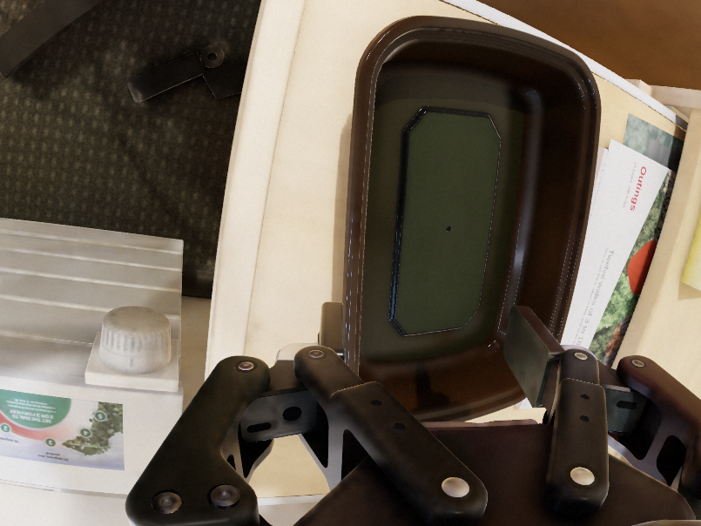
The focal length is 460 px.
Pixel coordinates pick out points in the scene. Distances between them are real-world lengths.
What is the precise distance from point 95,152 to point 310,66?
2.484 ft

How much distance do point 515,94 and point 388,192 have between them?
0.327 ft

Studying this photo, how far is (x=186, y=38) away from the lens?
77.2cm

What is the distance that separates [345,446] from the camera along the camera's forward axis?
0.096 metres

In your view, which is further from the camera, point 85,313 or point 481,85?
point 85,313

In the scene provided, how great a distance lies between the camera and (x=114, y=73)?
0.748 meters

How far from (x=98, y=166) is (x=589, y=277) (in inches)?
33.49

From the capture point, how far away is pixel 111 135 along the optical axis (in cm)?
78.6

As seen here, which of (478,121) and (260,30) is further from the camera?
(478,121)

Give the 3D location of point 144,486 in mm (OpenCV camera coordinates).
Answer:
(-37, 40, 70)

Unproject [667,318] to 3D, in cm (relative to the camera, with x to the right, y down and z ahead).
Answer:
(27.1, 4.5, 32.7)

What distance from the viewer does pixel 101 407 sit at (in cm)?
32.1

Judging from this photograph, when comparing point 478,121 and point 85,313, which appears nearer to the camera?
point 478,121

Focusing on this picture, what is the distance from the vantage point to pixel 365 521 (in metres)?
0.070

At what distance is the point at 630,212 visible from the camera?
30.8 centimetres

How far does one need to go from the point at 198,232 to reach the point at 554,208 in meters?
0.783

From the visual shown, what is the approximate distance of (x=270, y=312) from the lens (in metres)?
0.246
